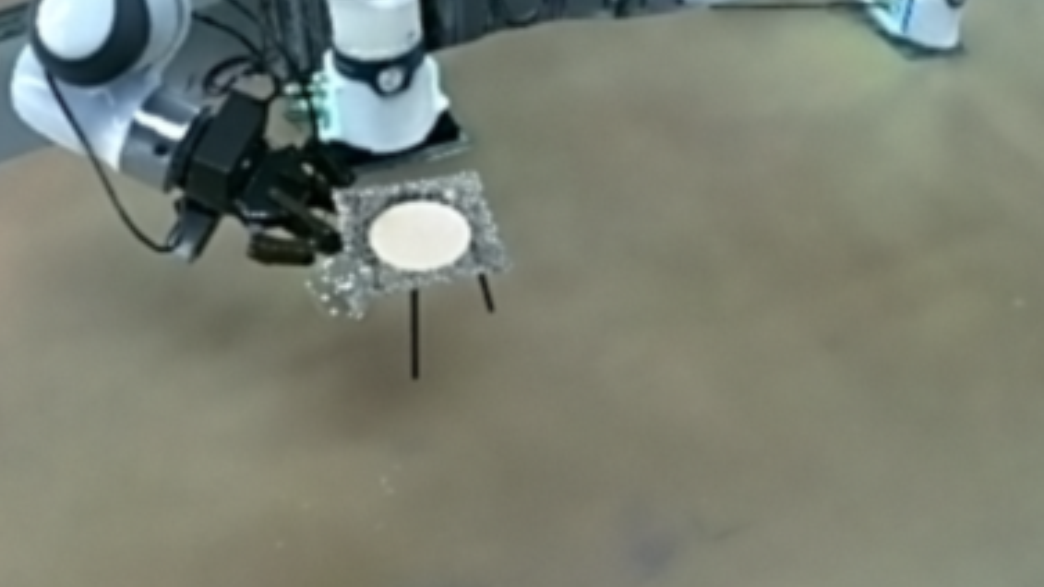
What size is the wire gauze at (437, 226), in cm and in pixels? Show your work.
Real span ≈ 12.5 cm
Edges: (343, 245), (492, 216)
Span in pixels = √((492 - 343)² + (245 - 216)²) = 152 px
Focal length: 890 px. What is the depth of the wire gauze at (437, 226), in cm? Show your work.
Depth = focal length · real span / span in pixels = 890 · 12.5 / 152 = 73.2 cm
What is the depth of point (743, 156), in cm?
117.1
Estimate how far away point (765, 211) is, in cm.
110.4
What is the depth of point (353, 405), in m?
0.926
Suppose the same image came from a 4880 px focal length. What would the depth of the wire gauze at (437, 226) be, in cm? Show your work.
Depth = focal length · real span / span in pixels = 4880 · 12.5 / 152 = 401.3 cm
